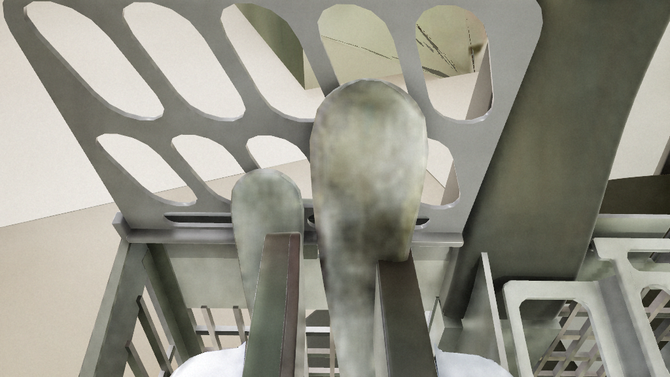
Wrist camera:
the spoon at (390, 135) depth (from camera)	0.07 meters
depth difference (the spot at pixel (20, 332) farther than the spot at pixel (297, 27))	1.00 meters
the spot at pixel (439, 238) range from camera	0.11 meters
